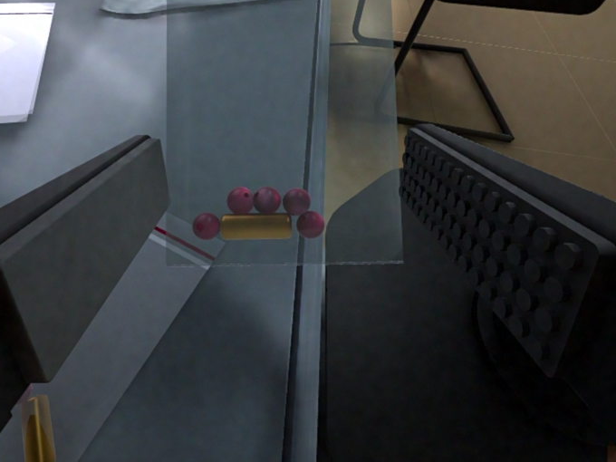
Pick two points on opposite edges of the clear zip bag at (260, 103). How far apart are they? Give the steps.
Physical span ≈ 6.6 cm
Edges: (166, 103), (395, 103)
Apparent span = 395 − 166 = 229 px
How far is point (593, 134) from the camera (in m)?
1.22
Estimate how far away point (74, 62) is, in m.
0.21
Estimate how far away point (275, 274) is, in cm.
14.6
